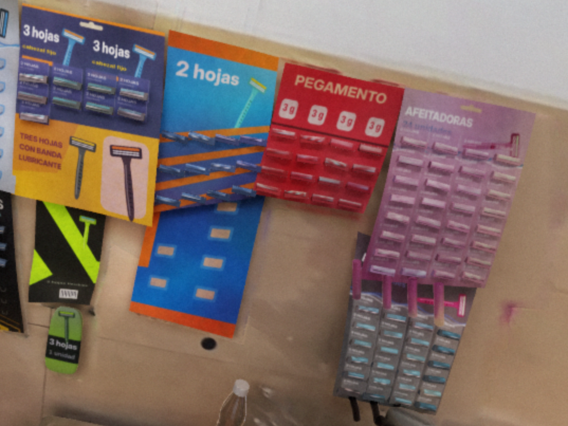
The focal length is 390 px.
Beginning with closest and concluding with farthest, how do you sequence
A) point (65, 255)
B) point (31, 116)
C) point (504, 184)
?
point (31, 116)
point (65, 255)
point (504, 184)

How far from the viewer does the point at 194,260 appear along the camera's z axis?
0.710 m

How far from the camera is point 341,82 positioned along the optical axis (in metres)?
0.665

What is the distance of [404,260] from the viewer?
0.739 meters

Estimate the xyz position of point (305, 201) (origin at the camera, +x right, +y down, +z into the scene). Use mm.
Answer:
(26, -20, 699)

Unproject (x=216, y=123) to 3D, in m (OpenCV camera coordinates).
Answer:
(-0.116, -0.148, 0.633)

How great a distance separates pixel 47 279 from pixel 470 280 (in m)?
0.768

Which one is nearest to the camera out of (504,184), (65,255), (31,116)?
(31,116)

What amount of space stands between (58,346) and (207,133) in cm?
52.1

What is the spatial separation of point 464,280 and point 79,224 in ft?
2.268

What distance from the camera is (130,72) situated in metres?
0.578

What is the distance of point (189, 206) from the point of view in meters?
0.660

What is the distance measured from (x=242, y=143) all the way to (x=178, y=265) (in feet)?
0.844

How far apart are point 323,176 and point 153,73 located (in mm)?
324

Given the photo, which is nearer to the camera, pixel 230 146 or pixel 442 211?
pixel 230 146

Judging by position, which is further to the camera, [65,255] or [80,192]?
[65,255]

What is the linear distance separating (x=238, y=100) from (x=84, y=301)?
1.569 feet

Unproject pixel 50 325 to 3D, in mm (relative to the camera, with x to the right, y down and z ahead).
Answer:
(-466, 223, 678)

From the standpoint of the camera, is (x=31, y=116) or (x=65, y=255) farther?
(x=65, y=255)

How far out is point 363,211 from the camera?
72.8cm

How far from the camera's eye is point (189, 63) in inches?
23.63

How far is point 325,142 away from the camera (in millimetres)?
667

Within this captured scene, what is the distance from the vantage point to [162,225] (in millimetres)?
677
